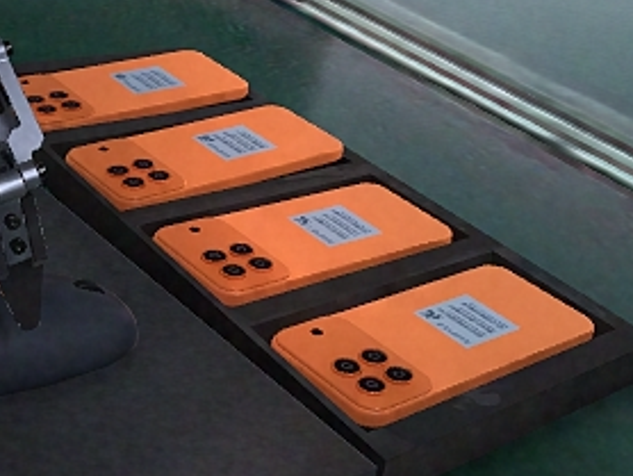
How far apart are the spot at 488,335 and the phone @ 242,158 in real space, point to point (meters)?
Roughly 0.215m.
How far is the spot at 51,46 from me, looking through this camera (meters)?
Roughly 0.993m.
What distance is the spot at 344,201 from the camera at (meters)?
Roughly 0.761m.
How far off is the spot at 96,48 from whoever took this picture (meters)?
Roughly 1.001m.
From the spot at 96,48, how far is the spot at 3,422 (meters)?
Roughly 0.539m.
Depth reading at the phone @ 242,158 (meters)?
Roughly 0.787m.
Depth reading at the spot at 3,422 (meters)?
Roughly 0.510m.
